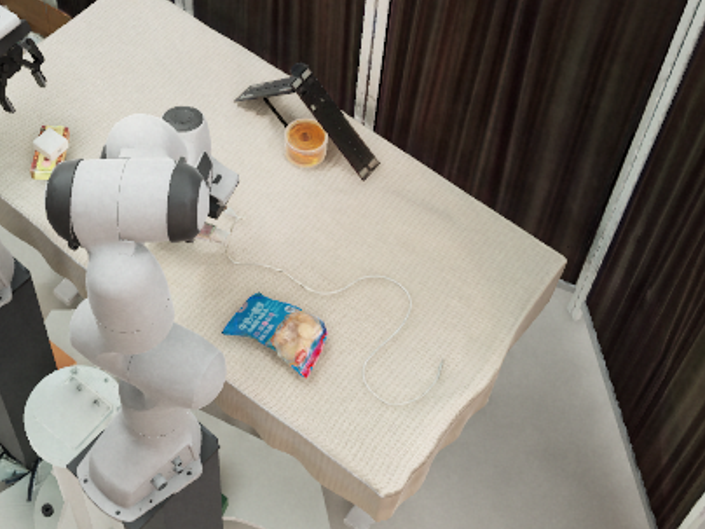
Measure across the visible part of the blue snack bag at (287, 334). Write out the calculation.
Physical size ~ 17.2 cm
Edge pixels: (239, 309), (321, 352)
Size in pixels = sqrt((321 - 239)**2 + (352 - 309)**2) = 93 px
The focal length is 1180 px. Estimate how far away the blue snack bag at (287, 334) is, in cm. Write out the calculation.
Distance from the camera = focal length * physical size / size in pixels = 1180 * 17.2 / 93 = 218.2 cm
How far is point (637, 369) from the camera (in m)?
2.66
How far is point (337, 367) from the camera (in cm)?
214.5
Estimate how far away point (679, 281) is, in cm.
239.3
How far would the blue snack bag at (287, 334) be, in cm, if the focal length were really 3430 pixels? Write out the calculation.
Distance from the camera = focal length * physical size / size in pixels = 3430 * 17.2 / 93 = 634.4 cm
